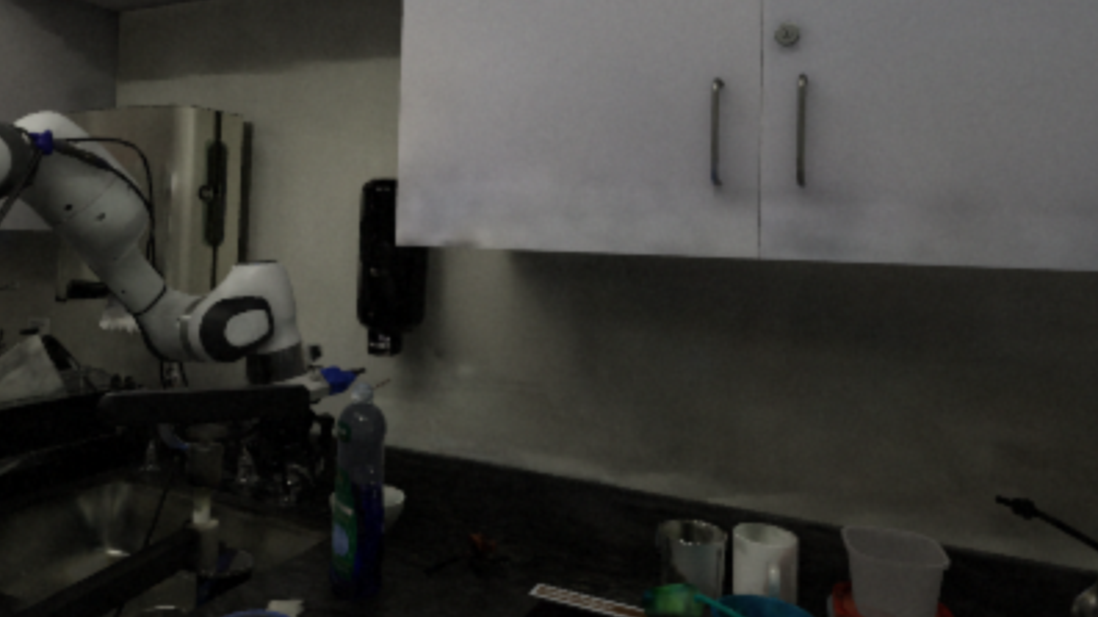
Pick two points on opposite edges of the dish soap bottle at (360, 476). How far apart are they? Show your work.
Actual size ≈ 27.4 cm
Endpoints: (354, 602), (366, 382)
Size in the image = √((366 − 354)² + (602 − 382)²) = 220 px
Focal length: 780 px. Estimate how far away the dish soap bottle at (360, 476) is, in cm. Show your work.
Distance = focal length × actual size / size in the image = 780 × 27.4 / 220 = 97.1 cm
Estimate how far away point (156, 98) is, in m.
1.664
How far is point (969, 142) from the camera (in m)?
0.701
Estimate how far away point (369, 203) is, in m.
1.258
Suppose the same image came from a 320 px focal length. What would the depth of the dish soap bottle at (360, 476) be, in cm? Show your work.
Distance = focal length × actual size / size in the image = 320 × 27.4 / 220 = 39.9 cm
